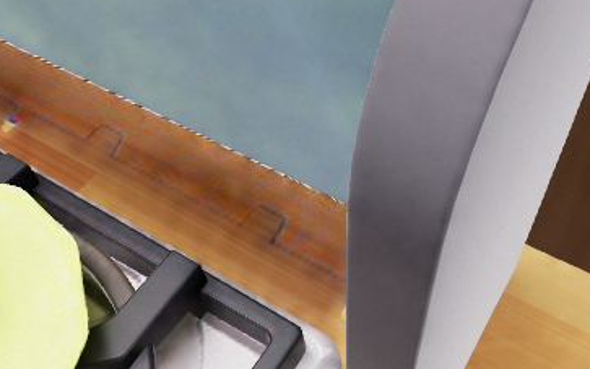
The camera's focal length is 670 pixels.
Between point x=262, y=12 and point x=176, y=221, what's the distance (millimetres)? Roughly 119 millimetres in a straight line.
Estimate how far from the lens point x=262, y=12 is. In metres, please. It's 0.112 metres away.
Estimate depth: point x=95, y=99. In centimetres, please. That's 25.6 centimetres.
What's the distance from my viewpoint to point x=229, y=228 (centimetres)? That's 21.6 centimetres.
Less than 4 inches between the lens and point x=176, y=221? no
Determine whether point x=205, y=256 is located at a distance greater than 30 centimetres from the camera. no
